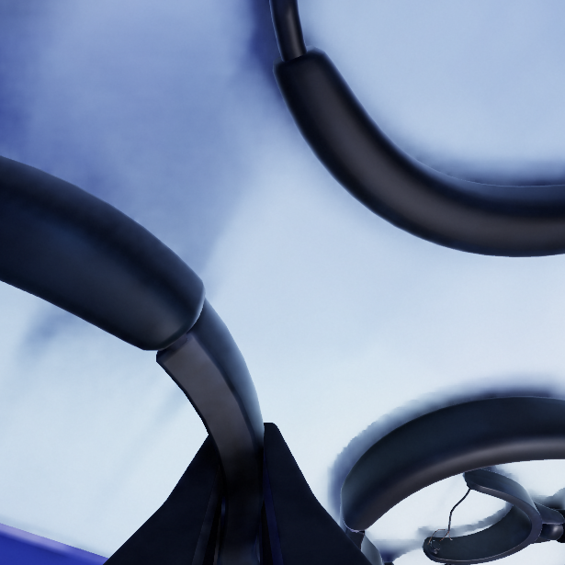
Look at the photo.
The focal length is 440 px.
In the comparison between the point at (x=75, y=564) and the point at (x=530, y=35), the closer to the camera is the point at (x=530, y=35).
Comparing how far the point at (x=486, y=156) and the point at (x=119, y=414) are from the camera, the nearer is the point at (x=486, y=156).
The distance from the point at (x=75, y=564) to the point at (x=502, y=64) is 0.327 meters.
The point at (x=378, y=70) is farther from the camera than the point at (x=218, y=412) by 0.051 meters.
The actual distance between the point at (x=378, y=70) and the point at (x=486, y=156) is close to 0.048 meters.
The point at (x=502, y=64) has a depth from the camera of 0.140 meters.
